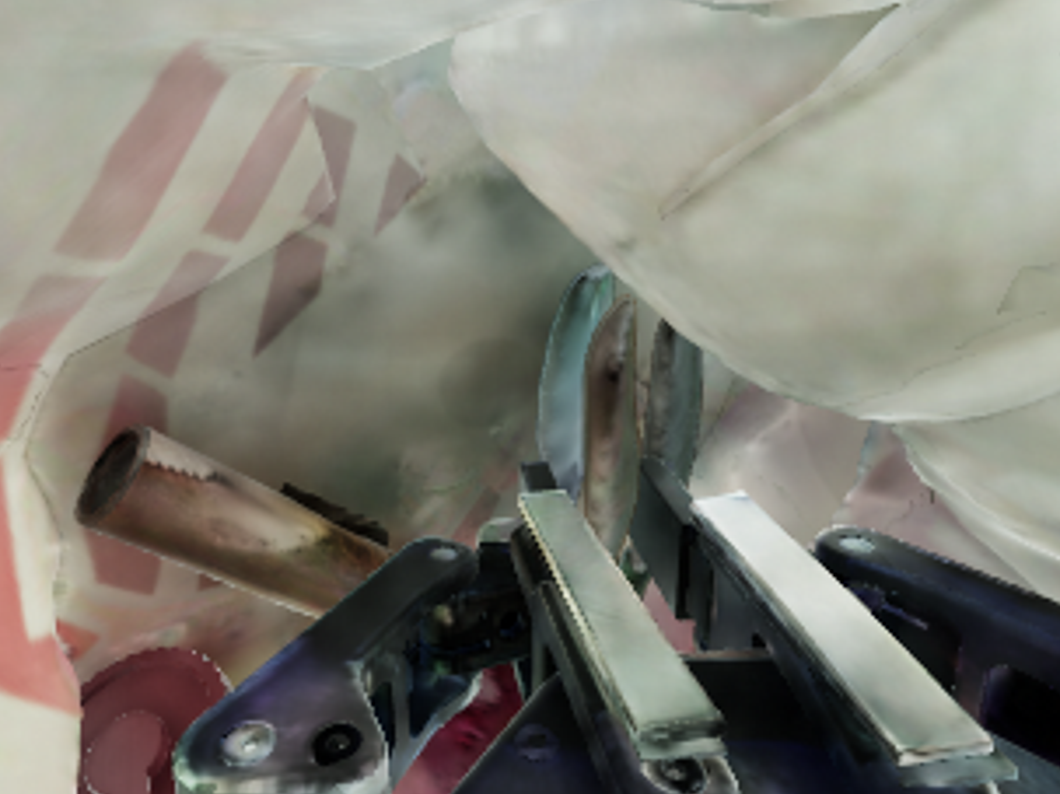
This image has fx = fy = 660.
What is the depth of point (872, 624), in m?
0.081
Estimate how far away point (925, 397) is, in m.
0.106
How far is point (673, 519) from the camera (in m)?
0.135
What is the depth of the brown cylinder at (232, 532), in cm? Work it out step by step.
Physical size ≈ 2.5 cm
Edges: (213, 580), (254, 479)
Size in pixels = √((254 - 213)² + (580 - 479)²) = 109 px
Distance = focal length · physical size / size in pixels = 660 · 2.5 / 109 = 15.1 cm
